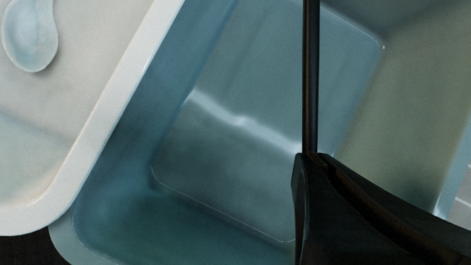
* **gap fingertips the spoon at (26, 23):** 24.5 cm
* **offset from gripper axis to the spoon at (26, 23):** left by 21.0 cm / up by 6.5 cm
